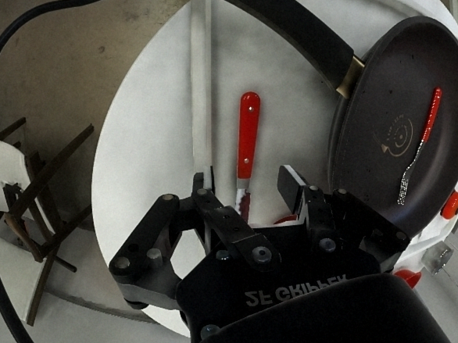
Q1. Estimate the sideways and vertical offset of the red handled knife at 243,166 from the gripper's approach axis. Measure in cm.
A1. 0.6cm to the right, then 1.2cm down

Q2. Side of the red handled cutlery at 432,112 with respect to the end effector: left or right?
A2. right

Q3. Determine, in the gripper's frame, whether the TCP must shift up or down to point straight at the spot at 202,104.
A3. up

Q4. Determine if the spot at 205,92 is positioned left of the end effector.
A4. yes

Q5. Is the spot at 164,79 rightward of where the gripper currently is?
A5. no

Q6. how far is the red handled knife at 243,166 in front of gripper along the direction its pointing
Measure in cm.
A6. 4.3cm

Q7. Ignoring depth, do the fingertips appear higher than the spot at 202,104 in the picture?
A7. no

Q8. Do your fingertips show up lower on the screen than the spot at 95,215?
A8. no

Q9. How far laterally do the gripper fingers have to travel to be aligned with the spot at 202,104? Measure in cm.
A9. 3.3cm to the left

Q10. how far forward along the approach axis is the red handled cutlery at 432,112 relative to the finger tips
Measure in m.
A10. 0.039m

